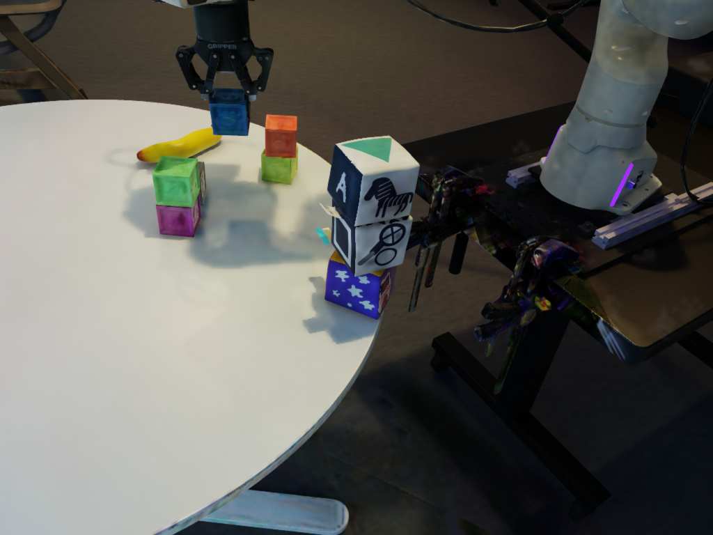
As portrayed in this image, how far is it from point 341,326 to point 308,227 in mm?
229

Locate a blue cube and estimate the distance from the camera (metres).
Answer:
[225,115], 0.894 metres

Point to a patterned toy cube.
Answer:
(368, 184)

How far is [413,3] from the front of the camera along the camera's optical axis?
69.4 cm

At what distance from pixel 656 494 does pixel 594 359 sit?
0.447 meters

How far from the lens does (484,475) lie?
1475 millimetres

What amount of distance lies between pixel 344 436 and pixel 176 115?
0.882m

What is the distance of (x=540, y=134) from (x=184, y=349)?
88.2 centimetres

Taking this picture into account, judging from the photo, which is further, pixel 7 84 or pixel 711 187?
pixel 7 84

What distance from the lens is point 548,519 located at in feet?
4.594

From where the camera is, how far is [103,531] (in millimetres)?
560

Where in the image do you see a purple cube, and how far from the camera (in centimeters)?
[185,225], 90.5 centimeters

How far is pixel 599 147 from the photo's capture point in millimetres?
911

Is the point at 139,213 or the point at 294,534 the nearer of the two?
the point at 139,213

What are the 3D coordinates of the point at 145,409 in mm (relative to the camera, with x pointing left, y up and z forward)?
(240, -161, 669)

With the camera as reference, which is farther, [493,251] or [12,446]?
[493,251]

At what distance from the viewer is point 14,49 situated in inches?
89.26

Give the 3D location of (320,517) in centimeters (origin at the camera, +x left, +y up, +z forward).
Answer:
(8.1, -56.3, 132.6)

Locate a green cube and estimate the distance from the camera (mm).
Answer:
(180, 183), 862 mm

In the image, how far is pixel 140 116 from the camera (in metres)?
1.208

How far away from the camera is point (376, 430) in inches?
60.92

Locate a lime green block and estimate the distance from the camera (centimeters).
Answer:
(282,171), 104.4 centimeters

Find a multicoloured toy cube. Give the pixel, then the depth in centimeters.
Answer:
[372, 297], 79.1 centimeters
